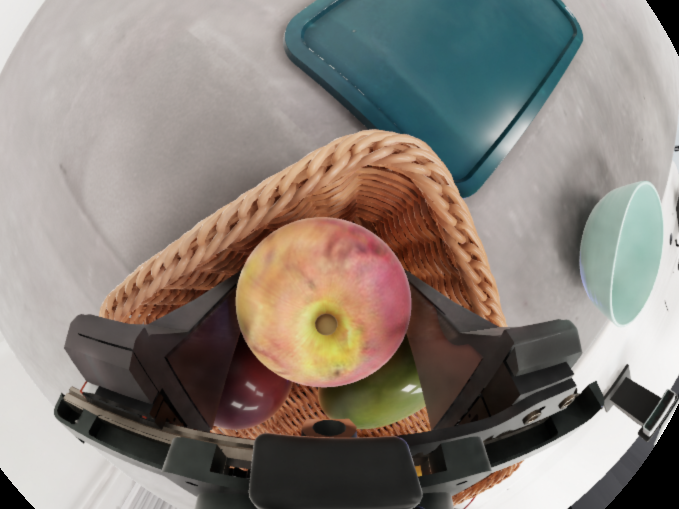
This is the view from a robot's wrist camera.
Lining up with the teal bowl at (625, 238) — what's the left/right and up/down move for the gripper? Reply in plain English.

It needs 29.7 cm right and 0.7 cm up.

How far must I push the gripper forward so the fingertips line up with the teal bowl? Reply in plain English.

About 2.5 cm, forward only.

